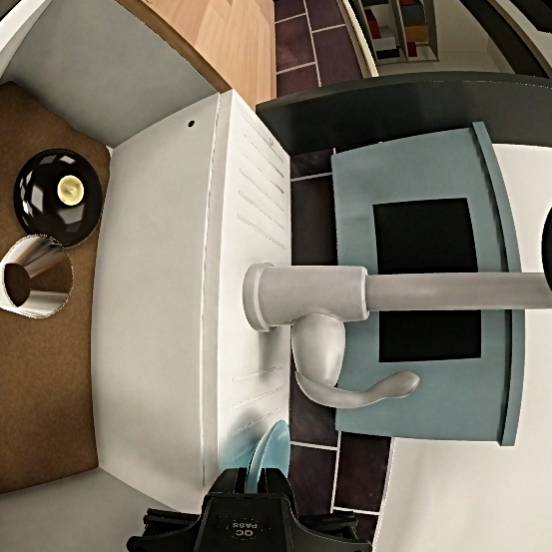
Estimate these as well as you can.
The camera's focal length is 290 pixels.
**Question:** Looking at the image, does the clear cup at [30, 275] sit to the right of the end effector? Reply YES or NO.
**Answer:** NO.

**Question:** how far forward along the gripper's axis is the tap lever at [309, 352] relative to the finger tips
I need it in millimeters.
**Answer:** 18 mm.

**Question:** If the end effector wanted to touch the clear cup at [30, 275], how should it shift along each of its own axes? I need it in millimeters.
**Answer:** Left: 164 mm / up: 131 mm / forward: 14 mm.

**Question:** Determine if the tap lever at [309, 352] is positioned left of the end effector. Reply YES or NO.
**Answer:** NO.

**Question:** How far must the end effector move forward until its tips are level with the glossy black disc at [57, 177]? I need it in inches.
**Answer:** 0.7 in.

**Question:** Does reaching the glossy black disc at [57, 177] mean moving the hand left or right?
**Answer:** Left.

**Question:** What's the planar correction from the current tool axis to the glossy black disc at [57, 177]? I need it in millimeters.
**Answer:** Left: 153 mm / up: 209 mm.

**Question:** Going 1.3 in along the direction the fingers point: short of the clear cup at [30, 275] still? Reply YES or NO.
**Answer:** NO.

